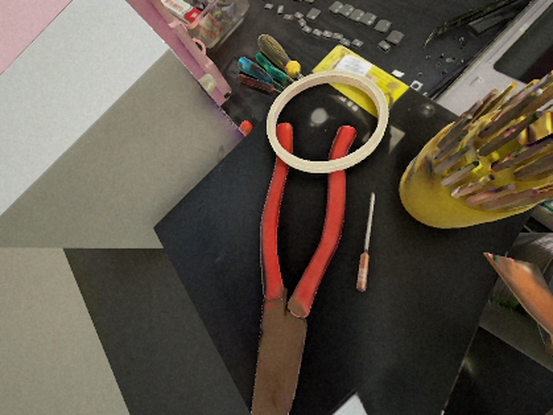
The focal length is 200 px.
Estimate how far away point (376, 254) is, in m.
0.132
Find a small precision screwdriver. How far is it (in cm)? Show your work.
Pixel: (362, 266)
Endpoints: (360, 290), (372, 193)
Span in the image = sqrt((372 - 360)^2 + (290 - 193)^2) = 98 px
Real span: about 6.3 cm
Distance from the camera = focal length * real span / span in the image = 200 * 6.3 / 98 = 12.9 cm
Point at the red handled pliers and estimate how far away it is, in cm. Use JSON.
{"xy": [272, 374], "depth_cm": 12.6}
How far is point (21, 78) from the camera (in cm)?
12.6
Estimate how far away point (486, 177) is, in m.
0.067
